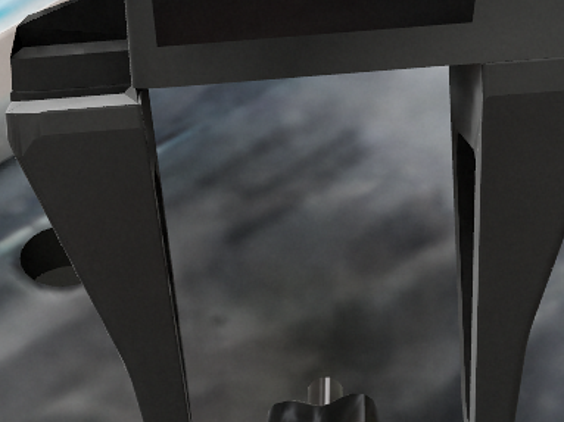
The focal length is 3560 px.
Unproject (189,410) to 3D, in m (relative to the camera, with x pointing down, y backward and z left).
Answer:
(0.032, -0.564, 0.015)

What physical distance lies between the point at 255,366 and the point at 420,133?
66 mm

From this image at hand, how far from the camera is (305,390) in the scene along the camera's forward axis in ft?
1.971

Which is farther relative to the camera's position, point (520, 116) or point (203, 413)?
point (203, 413)

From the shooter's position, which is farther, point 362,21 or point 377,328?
point 377,328

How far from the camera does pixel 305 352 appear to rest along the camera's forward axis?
60.7 centimetres

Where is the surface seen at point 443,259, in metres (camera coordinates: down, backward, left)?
(0.009, -0.623, -0.028)

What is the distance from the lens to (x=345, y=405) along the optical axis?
56.1 cm

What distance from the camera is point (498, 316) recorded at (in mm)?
542

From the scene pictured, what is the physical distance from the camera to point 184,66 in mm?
523

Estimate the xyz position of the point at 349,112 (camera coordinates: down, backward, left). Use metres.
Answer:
(-0.018, -0.654, -0.012)

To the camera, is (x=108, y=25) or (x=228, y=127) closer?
(x=108, y=25)

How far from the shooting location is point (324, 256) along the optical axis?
0.625 meters

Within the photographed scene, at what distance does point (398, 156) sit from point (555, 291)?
0.045m

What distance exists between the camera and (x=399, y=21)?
47.0cm

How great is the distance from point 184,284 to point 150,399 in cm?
8.1

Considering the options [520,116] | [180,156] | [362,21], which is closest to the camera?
[362,21]

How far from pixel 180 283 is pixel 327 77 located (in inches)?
2.39

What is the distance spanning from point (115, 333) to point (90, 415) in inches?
2.54

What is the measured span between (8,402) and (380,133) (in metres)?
0.092

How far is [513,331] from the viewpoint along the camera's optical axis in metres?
0.543

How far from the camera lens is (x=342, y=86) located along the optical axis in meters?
0.659

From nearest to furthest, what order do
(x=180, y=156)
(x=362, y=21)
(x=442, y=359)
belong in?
(x=362, y=21), (x=442, y=359), (x=180, y=156)
